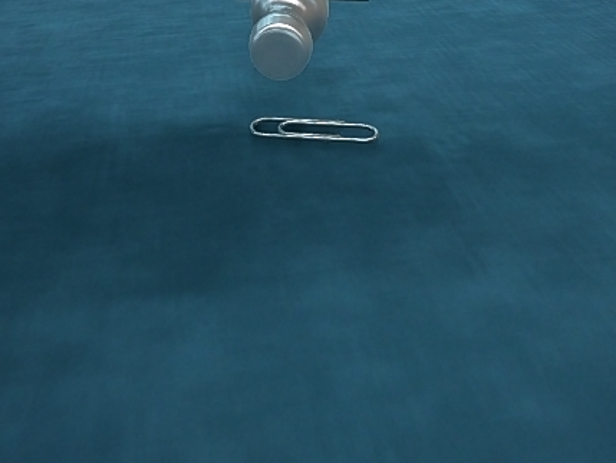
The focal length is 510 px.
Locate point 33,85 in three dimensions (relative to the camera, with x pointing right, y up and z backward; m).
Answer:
(-0.070, 0.037, -0.131)

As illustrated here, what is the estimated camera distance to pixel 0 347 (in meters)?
0.072

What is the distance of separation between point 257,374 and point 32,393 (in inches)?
1.14

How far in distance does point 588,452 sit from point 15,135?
0.394ft

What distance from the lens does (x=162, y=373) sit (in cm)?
6.9

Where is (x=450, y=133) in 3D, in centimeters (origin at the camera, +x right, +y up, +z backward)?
(3.1, 2.2, -11.3)

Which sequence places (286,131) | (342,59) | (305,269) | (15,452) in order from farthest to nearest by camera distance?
(342,59) → (286,131) → (305,269) → (15,452)

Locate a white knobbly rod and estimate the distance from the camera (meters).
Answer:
(283, 6), 0.065 meters

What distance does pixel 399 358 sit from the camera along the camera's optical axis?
7.0 centimetres

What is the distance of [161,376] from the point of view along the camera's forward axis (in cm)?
6.8

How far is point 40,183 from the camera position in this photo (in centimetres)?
10.0

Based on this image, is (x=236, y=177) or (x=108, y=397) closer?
(x=108, y=397)

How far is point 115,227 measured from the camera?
0.090 metres

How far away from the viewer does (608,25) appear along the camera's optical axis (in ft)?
0.524

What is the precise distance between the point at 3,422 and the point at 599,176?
10.7cm

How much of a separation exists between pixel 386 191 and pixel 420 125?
0.026 meters

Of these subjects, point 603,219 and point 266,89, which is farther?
point 266,89

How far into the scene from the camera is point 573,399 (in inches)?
2.59
